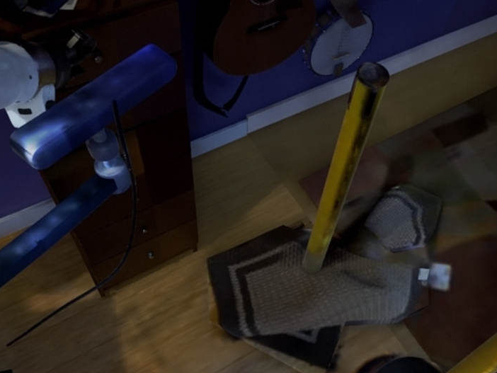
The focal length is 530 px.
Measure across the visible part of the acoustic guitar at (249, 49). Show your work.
Real size ≈ 34.1 cm
Edge pixels: (193, 49), (297, 49)
Apparent size = 297 - 193 = 104 px
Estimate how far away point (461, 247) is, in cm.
209.9
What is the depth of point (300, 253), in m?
1.950
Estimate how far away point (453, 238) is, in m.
2.115
